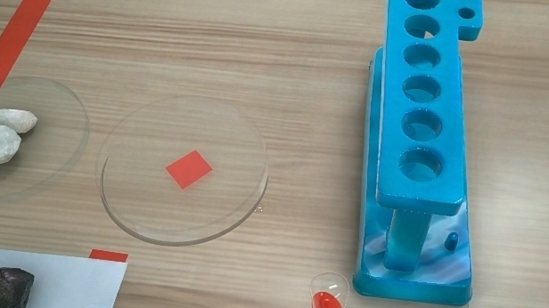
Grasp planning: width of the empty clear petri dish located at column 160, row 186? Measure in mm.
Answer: About 98 millimeters
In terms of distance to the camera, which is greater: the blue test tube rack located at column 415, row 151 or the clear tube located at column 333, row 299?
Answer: The blue test tube rack
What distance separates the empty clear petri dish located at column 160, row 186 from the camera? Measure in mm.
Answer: About 334 millimeters
